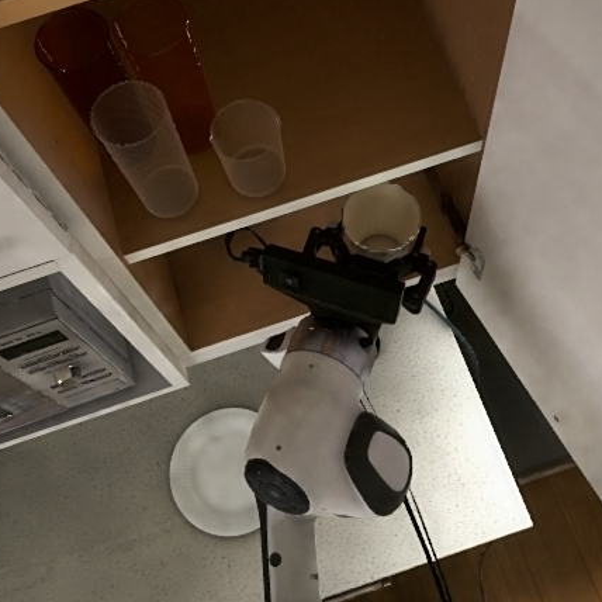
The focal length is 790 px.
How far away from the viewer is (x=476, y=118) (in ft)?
2.417

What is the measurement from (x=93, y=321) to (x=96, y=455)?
696 mm

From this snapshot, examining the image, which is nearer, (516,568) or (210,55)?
(210,55)

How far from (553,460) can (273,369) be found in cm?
71.0

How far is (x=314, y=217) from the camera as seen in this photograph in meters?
1.028

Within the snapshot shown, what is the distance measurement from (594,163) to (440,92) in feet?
0.792

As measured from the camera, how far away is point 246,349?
5.093 ft

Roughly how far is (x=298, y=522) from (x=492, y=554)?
1558 millimetres

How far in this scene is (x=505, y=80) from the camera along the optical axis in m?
0.609

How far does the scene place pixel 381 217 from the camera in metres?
0.953

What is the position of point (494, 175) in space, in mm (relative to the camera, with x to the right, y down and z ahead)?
(178, -116, 726)

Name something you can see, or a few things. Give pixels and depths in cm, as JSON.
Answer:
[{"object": "short drinking glass", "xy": [241, 131], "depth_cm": 72.4}, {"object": "clear drinking glass", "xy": [137, 125], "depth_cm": 68.3}]

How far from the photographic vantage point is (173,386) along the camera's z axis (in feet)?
3.289

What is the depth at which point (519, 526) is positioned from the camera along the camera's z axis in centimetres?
139.7

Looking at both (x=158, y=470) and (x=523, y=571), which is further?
(x=523, y=571)

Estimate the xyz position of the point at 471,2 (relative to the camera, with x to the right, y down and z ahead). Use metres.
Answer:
(0.141, -0.247, 0.643)

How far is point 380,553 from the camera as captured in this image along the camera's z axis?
140.4cm
